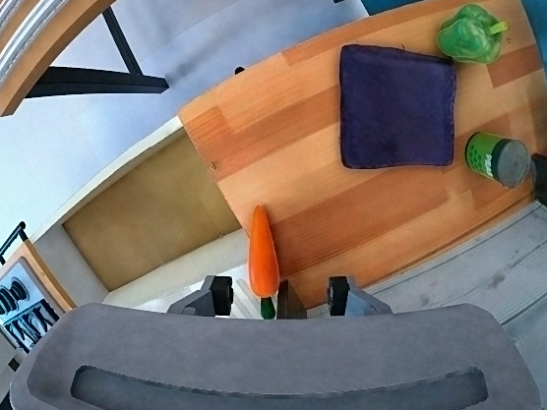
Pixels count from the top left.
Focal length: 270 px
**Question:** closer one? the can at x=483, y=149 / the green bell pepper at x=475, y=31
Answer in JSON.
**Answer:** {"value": "green bell pepper"}

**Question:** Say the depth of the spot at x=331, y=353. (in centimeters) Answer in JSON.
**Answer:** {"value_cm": 8.5}

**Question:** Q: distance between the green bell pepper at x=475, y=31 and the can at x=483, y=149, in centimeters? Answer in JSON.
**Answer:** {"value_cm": 10.5}

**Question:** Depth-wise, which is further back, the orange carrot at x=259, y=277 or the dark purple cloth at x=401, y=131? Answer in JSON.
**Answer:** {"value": "orange carrot"}

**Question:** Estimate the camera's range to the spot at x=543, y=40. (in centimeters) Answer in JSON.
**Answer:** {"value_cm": 15.8}

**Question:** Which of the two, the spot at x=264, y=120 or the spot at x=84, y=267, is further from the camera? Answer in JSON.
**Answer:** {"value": "spot at x=84, y=267"}

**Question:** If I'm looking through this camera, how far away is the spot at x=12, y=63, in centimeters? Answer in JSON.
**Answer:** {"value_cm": 18.7}

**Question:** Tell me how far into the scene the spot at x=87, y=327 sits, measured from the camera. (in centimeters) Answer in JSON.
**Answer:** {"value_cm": 8.9}

